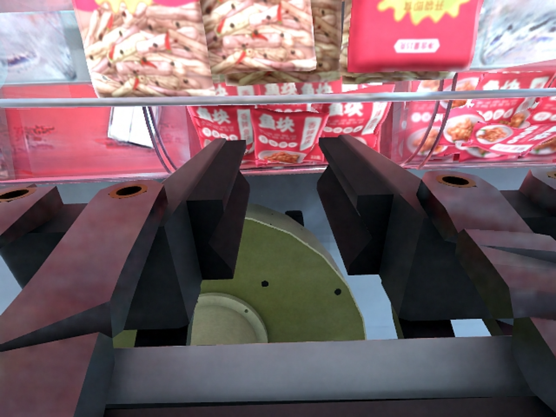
A string stretched from the spot at pixel (189,41) to the spot at pixel (321,327) would measure 47.5 centimetres.
The camera is separated from the spot at pixel (335,16) by 16.5 centimetres.
The image puts the spot at pixel (314,274) at a depth of 46.8 centimetres.
Comparing the spot at pixel (374,348) and the spot at pixel (274,265), the more distant object is the spot at pixel (274,265).
For the spot at pixel (143,24) versus the spot at pixel (321,327), closer to the camera is the spot at pixel (143,24).
By my estimate, the spot at pixel (189,41) is 14.7 centimetres from the camera.
